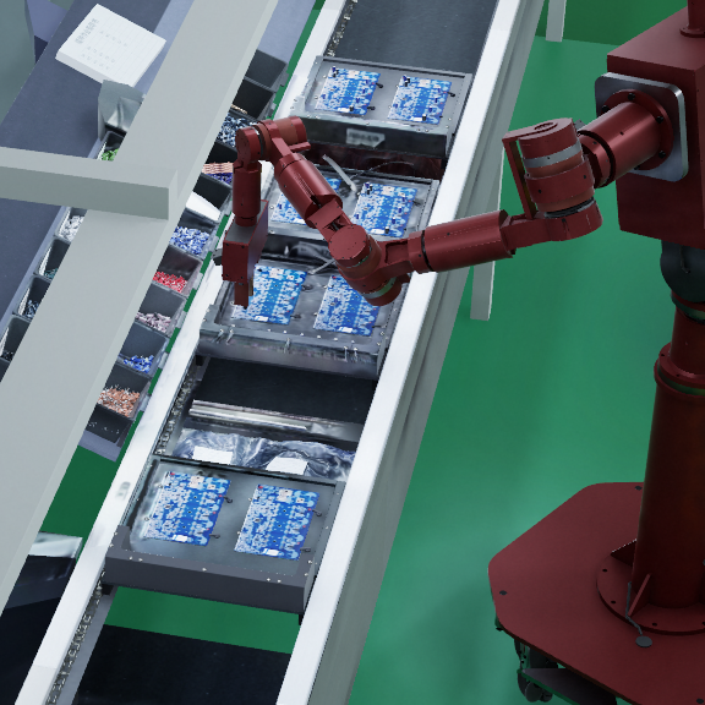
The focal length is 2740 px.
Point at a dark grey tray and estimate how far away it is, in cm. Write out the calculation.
Pixel: (201, 564)
Opposite edges: (123, 522), (324, 553)
Span in the image = sqrt((324 - 123)**2 + (553 - 522)**2) = 203 px
Actual span ~ 30.1 cm
Depth = focal length * actual span / span in the image = 2740 * 30.1 / 203 = 406.3 cm
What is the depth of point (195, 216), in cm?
468.8
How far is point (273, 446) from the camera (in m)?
4.345
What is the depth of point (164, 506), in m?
4.078
